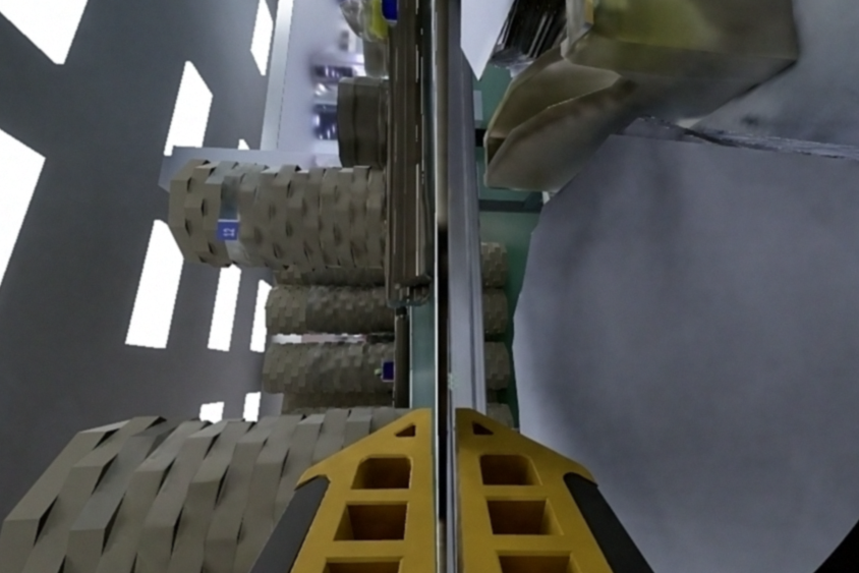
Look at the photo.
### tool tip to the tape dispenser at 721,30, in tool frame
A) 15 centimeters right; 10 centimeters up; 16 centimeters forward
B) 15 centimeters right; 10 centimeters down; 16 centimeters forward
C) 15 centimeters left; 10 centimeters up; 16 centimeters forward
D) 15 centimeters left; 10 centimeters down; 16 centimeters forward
A

